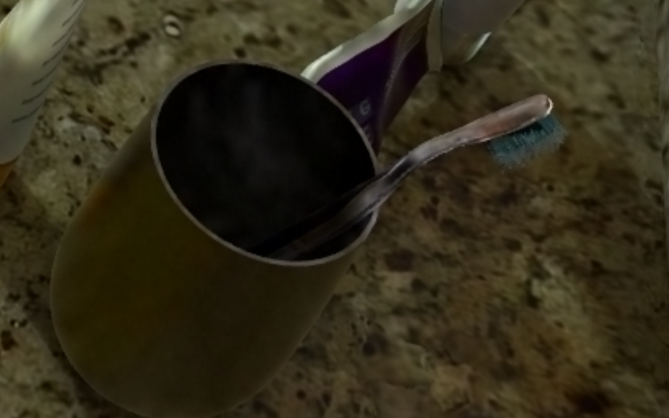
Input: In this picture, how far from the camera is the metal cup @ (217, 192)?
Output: 1.39 metres
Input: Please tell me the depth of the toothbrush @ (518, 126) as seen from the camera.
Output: 1.28 metres
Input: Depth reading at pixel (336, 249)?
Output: 1.35 metres
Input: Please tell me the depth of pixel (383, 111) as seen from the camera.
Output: 1.47 metres
